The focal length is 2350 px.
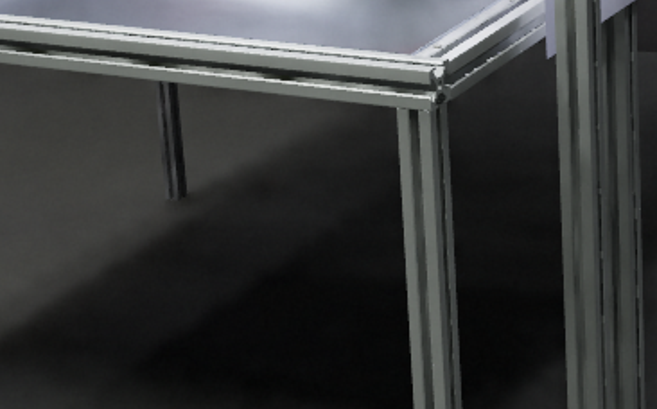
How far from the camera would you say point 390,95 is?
2.441 meters

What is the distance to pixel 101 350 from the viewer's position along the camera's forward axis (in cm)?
368.4

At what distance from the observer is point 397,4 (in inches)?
104.19

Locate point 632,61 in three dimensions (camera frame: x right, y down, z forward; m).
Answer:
(0.372, -0.174, 2.882)

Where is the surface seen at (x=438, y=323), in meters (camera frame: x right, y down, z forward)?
(0.117, 0.127, 2.513)

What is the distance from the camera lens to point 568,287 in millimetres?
2718

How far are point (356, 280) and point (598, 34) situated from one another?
132.9 centimetres

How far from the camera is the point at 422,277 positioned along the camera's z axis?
2516 mm

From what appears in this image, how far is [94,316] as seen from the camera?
150.24 inches

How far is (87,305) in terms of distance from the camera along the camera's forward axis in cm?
386.1

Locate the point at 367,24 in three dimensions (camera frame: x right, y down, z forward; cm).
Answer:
(4.2, -19.8, 258.1)

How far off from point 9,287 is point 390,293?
0.651 meters

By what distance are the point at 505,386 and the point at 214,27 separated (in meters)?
1.047

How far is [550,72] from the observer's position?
16.052 ft

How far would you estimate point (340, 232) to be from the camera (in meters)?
4.102
